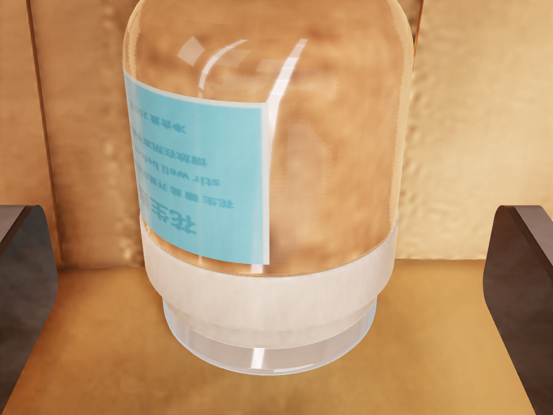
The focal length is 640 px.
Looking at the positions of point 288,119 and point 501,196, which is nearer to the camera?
point 288,119

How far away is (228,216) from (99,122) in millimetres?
85

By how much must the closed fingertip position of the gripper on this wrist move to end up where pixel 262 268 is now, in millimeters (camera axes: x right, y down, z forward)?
(-2, 10, 20)

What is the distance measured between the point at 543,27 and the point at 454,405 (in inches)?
4.42

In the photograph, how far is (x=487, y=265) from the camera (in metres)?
0.126

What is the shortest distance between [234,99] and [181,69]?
0.51 inches

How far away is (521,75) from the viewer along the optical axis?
197 mm

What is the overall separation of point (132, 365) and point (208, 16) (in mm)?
111

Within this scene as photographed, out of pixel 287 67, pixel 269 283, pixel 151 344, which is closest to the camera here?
pixel 287 67

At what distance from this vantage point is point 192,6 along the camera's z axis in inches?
5.25

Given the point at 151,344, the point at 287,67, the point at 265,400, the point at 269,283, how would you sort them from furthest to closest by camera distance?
the point at 151,344 > the point at 265,400 > the point at 269,283 > the point at 287,67

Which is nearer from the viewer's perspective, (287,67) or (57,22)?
(287,67)

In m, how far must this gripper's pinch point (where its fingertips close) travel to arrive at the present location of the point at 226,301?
0.033

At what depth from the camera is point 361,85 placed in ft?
0.441

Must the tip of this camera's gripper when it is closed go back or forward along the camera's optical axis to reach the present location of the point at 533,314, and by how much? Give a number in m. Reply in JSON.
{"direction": "back", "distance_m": 0.027}

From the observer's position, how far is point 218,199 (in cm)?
14.2

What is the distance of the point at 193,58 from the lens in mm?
131

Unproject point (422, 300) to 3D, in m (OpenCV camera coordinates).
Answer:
(0.049, 0.031, 0.215)

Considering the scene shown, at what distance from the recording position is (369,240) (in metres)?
0.158

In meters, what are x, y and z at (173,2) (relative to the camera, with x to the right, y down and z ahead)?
(-0.022, -0.044, 0.137)

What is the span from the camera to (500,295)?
118mm

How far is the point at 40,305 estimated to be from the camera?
0.392 feet

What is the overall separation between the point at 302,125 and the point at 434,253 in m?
0.114

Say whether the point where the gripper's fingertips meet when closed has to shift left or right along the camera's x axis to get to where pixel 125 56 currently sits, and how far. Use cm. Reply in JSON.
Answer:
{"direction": "left", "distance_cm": 3.3}

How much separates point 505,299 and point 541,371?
0.059 feet

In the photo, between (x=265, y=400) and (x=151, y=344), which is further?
(x=151, y=344)

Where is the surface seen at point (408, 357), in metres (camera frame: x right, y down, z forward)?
(0.040, 0.045, 0.193)
